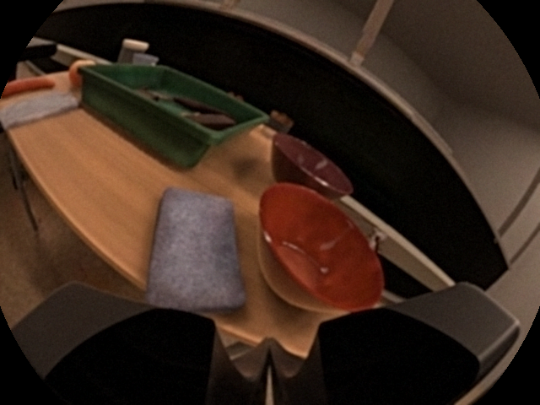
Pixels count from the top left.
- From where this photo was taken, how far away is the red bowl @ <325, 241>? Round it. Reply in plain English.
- 9 inches from the camera.
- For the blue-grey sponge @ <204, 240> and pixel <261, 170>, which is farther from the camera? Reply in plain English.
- The farther one is pixel <261, 170>.
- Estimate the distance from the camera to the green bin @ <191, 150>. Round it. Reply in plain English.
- Looks like 9 inches.
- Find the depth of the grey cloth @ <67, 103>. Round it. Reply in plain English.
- 7 inches or so.
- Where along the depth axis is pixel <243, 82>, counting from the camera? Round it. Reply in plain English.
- Roughly 27 inches from the viewpoint.
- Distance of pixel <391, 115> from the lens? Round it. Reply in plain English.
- About 24 inches.
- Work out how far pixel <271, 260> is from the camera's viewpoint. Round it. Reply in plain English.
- 5 inches, roughly.
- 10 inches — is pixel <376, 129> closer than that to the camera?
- No.
